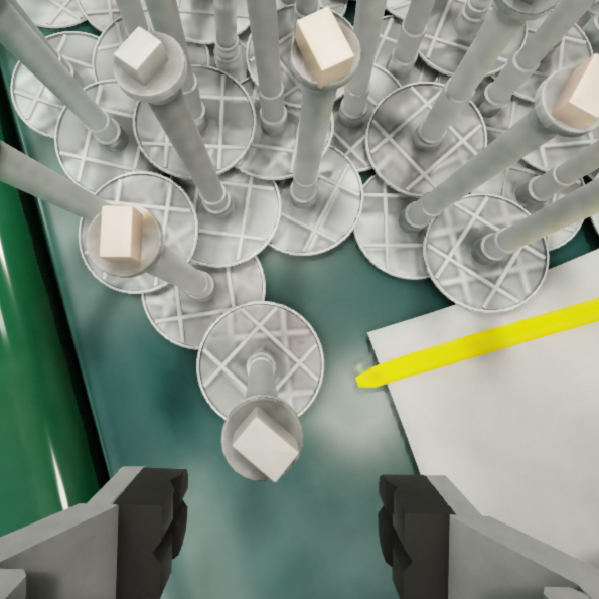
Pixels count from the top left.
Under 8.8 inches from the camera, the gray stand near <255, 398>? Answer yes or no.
yes
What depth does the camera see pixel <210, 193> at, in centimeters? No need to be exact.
22 centimeters
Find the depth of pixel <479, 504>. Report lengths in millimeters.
256 millimeters
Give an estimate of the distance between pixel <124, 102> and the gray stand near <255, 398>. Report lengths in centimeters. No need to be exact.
27 centimeters
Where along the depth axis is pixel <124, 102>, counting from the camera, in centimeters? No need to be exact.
26 centimeters
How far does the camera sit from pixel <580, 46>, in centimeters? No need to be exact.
30 centimeters
